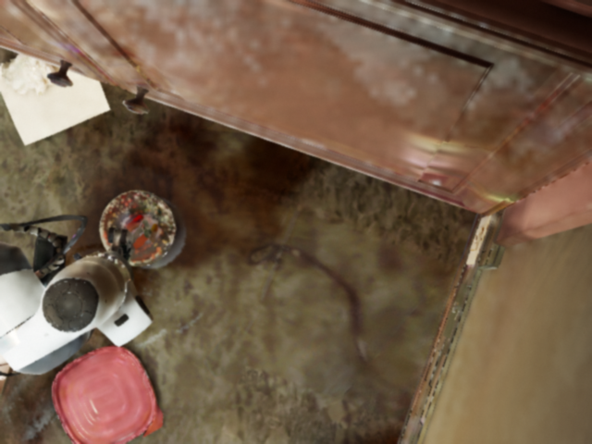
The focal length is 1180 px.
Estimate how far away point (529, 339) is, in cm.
102.2
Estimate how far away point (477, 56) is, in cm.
64.1
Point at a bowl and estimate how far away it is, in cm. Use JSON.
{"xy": [149, 206], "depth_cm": 191.6}
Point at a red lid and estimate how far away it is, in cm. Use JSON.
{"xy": [114, 400], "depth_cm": 190.2}
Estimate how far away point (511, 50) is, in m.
0.57
